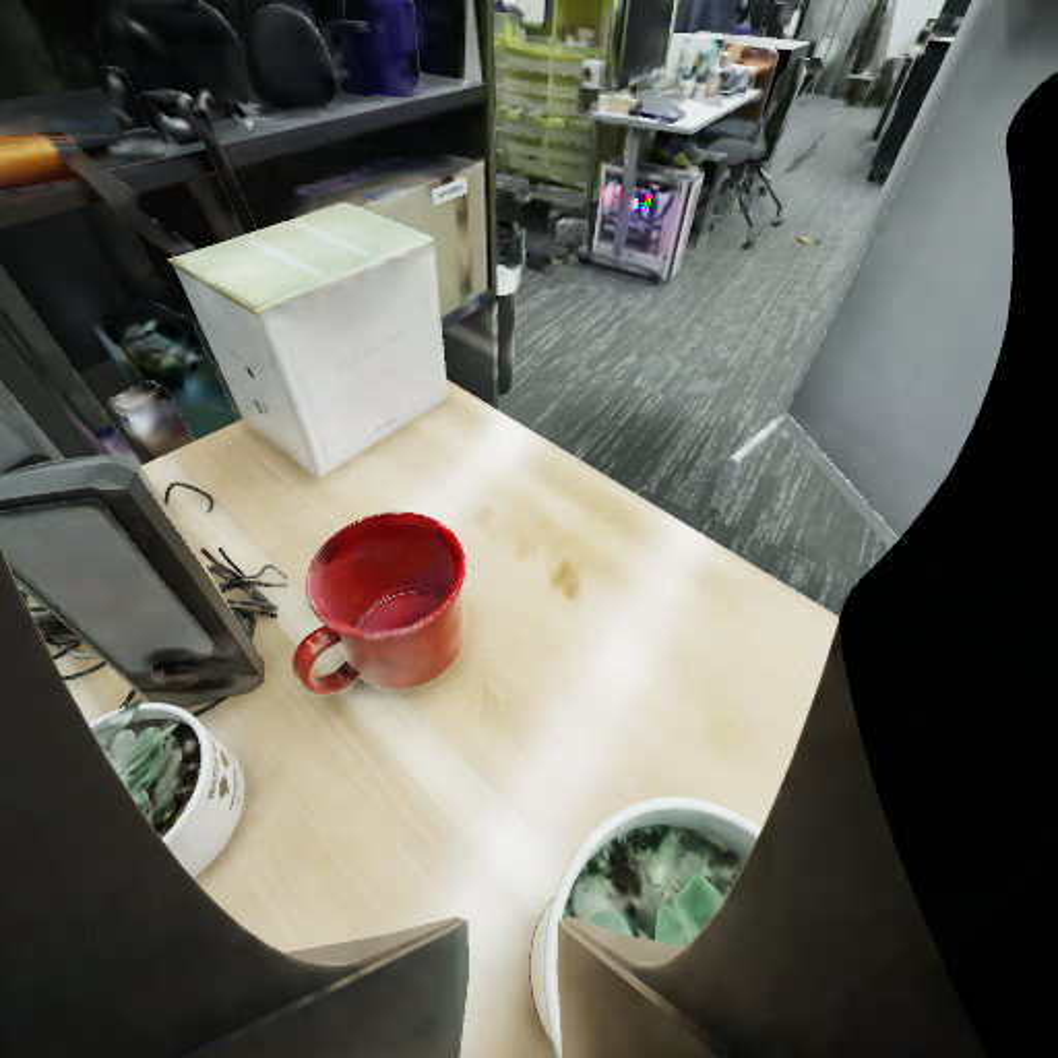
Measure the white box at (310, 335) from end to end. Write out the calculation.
Actual span ~ 19.8 cm
Edge pixels: (225, 376), (437, 276)
Apparent span = sqrt((437 - 225)**2 + (376 - 276)**2) = 234 px
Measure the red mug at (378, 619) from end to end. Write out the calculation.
Actual span ~ 10.9 cm
Edge pixels: (377, 687), (382, 512)
Apparent span = sqrt((382 - 377)**2 + (687 - 512)**2) = 175 px
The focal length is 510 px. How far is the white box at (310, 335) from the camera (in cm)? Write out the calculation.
Depth = focal length * actual span / apparent span = 510 * 19.8 / 234 = 43.2 cm
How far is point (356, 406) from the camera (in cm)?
44.3
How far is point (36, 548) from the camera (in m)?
0.214
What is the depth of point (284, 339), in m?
0.361
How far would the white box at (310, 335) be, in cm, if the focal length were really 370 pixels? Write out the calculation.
Depth = focal length * actual span / apparent span = 370 * 19.8 / 234 = 31.3 cm
